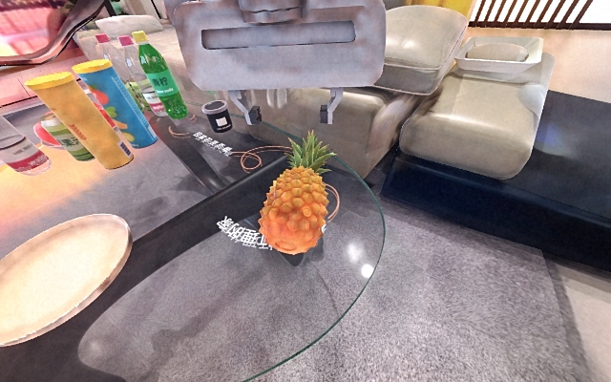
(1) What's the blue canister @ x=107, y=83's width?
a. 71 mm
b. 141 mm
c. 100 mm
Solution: a
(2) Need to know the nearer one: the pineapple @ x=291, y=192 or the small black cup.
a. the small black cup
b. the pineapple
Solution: b
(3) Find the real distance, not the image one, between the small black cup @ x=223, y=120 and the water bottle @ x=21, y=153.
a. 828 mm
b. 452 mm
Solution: b
